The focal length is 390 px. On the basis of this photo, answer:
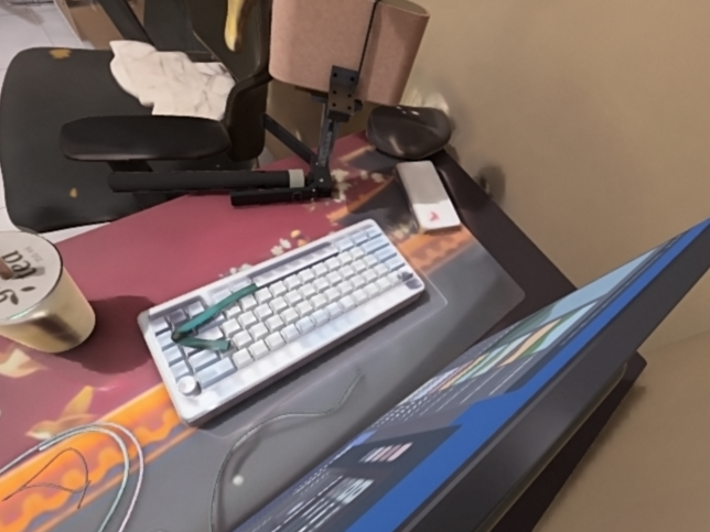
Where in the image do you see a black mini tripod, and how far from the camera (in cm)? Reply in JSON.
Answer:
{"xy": [320, 178], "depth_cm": 57.6}

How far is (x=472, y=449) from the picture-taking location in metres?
0.126

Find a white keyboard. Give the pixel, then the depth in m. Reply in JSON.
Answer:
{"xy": [298, 281], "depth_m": 0.482}

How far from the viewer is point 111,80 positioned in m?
0.971

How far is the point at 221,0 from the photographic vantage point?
865mm

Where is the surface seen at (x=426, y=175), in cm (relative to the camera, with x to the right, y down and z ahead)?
(12.6, -15.1, 64.0)

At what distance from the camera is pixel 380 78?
1.338 feet

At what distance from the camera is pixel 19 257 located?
1.149 ft

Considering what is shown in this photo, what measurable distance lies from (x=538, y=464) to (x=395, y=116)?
0.575 meters

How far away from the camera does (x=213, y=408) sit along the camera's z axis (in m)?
0.404

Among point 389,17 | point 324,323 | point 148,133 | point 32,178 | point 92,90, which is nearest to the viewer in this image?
point 389,17

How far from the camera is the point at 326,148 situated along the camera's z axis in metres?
0.480

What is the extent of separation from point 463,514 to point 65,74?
1206 millimetres

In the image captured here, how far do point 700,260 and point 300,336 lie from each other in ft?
1.208

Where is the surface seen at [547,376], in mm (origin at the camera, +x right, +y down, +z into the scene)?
(76, 43, 145)

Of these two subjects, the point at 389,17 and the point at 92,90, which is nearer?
the point at 389,17

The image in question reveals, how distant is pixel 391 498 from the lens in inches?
5.38

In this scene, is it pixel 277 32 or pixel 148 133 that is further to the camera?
pixel 148 133

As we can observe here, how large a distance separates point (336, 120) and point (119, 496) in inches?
16.45
